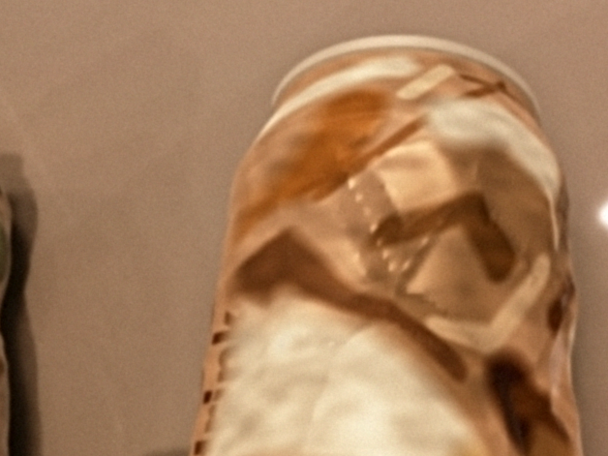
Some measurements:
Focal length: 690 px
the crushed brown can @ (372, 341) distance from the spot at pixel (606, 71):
11 centimeters
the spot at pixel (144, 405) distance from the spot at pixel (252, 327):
8 centimeters
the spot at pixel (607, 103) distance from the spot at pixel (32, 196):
17 centimeters
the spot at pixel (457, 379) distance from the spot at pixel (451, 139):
4 centimeters
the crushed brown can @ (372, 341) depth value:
9 centimeters
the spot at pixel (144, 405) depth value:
17 centimeters
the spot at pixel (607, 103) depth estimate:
16 centimeters
